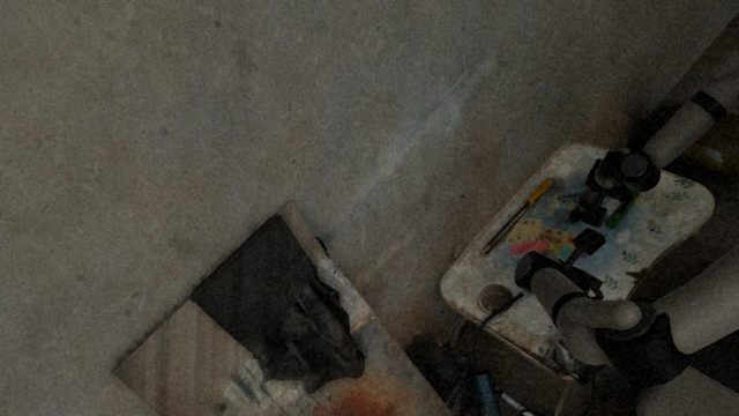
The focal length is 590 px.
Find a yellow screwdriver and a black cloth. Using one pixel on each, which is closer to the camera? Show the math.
Yellow screwdriver: at (536, 194), depth ≈ 148.2 cm
Black cloth: at (296, 332), depth ≈ 97.8 cm
Depths: 97.8 < 148.2
Answer: black cloth
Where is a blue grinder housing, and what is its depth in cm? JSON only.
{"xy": [489, 403], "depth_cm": 129.6}
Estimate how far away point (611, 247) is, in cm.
134.7
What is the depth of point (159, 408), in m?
0.883
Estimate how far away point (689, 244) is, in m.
1.571
